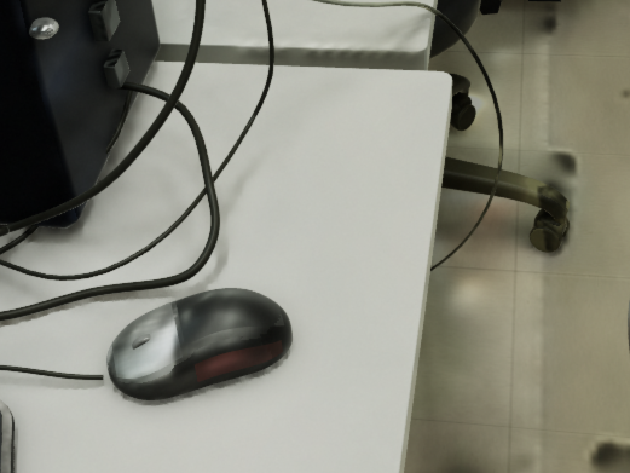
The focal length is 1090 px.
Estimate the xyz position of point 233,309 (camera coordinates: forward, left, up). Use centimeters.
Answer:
(67.3, 5.0, -4.5)

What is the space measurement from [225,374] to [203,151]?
0.176 meters

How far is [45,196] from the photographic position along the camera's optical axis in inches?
30.41

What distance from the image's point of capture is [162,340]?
2.202ft

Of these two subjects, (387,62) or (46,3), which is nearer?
(46,3)

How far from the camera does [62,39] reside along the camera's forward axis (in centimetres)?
74.2

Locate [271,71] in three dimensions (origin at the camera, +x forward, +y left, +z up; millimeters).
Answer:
(798, 32, 120)

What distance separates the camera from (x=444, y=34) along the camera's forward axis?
144.2 cm

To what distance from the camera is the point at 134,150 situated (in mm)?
730

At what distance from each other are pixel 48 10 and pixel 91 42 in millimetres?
83

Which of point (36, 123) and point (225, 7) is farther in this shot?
point (225, 7)

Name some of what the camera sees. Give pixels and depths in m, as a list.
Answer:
- computer mouse (200, 351): 0.663 m
- swivel seat (552, 200): 1.676 m

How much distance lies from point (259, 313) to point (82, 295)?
13.6 cm

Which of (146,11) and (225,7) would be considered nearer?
(146,11)

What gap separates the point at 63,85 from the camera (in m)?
0.750

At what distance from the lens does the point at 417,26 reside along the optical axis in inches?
38.08

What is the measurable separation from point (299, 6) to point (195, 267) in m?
0.364

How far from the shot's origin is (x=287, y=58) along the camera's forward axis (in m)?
0.964
